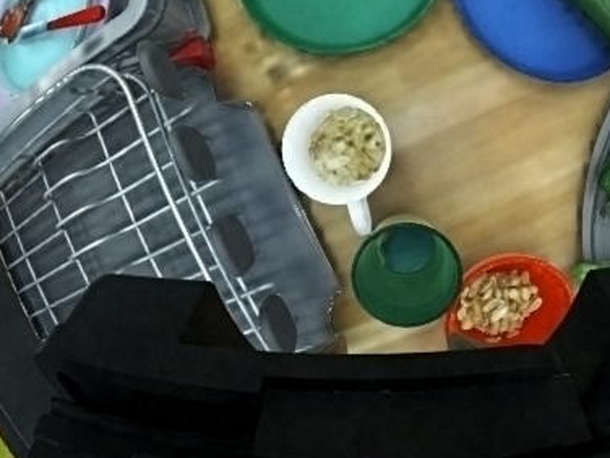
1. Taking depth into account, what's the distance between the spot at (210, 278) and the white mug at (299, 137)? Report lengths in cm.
12.0 centimeters
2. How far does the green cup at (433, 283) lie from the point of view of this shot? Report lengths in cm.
31.6 centimeters
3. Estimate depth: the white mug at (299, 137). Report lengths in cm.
30.3 centimeters
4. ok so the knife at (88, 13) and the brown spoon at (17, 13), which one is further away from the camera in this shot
The brown spoon
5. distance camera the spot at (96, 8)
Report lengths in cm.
32.8 centimeters
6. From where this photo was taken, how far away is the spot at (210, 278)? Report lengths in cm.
26.6 centimeters
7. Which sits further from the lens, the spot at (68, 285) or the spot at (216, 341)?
The spot at (68, 285)
